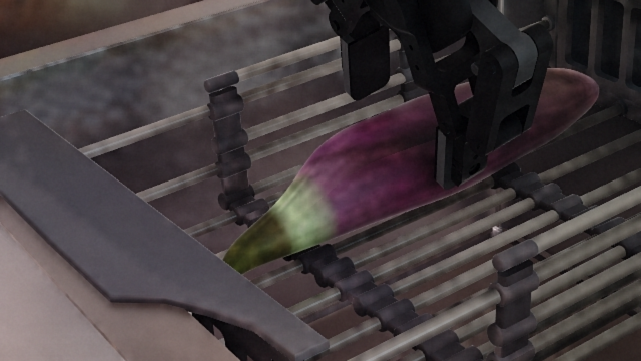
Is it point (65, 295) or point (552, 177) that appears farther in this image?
point (552, 177)

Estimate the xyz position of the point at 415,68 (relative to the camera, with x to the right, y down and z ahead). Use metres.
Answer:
(0.037, -0.044, 0.456)

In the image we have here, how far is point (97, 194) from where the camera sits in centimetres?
42.2

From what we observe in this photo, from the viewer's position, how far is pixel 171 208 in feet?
1.999

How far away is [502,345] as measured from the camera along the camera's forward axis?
0.400 metres

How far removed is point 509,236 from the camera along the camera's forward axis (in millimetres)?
516

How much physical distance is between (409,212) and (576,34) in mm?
180

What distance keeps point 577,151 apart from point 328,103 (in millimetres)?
184

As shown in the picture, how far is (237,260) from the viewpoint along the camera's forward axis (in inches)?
18.71

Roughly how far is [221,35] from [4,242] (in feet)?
0.707

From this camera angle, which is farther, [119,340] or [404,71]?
[404,71]

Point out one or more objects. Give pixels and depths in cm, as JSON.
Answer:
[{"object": "metal drying rack", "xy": [139, 235], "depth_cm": 39.4}]

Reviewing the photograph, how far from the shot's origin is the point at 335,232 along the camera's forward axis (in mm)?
499

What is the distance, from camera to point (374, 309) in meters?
0.474

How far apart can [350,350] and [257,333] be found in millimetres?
325

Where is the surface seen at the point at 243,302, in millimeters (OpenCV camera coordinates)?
(-24, 37, 355)

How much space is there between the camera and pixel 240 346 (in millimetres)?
364

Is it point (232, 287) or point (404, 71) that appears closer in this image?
point (232, 287)
